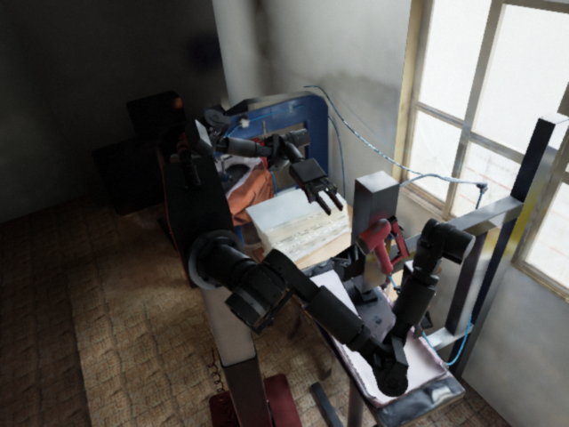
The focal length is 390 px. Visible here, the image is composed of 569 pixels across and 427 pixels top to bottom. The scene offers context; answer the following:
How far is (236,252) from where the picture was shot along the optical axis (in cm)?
97.6

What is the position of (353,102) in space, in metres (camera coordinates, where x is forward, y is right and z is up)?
(2.232, 0.393, 0.631)

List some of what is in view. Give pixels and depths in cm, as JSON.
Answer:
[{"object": "staple gun", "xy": [382, 226], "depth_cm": 102.4}, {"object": "white foam sheet", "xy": [260, 213], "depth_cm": 193.4}, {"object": "dark flat platform", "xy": [393, 414], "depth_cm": 115.0}]

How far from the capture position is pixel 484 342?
202.9 cm

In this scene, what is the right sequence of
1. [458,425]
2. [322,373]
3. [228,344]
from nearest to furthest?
1. [228,344]
2. [458,425]
3. [322,373]

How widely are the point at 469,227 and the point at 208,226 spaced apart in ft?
2.83

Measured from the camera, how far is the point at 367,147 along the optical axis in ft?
7.45

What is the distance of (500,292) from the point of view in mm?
1801

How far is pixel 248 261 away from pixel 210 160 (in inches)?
18.57

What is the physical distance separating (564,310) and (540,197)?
18.68 inches

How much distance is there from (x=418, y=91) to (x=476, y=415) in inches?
69.14

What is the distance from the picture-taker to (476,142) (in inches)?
64.12

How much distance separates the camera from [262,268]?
0.87 meters

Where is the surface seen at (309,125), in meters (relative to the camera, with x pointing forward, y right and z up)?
(2.407, 0.156, 0.538)

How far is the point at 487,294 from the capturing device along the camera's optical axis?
168.3 cm

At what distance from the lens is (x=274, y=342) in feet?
8.48

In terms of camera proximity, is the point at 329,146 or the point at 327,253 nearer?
the point at 327,253

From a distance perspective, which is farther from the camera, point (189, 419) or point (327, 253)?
point (189, 419)
